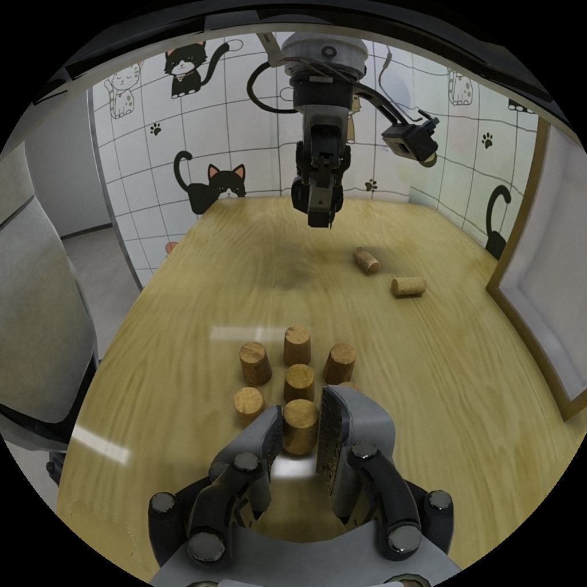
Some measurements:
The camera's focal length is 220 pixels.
The brown cork seen at (255, 356) or the point at (458, 179): which one is nearer the camera?
Answer: brown cork seen at (255, 356)
Is the point at (114, 185) nearer the camera than the point at (281, 539), or is it the reverse?
Answer: point at (281, 539)
Please tell me the depth of the point at (253, 442) as seen from the camera. [metres] Leave out the unit.
Answer: 0.073
I'd like the distance from the camera to the point at (489, 364). [metres] Leave out the unit.
Answer: 0.154
the depth at the point at (157, 331) (metres)? Leave out the unit.
Answer: 0.193
In this picture, how far from the camera is the point at (62, 300) (metres)? Leave out the unit.
Answer: 0.135
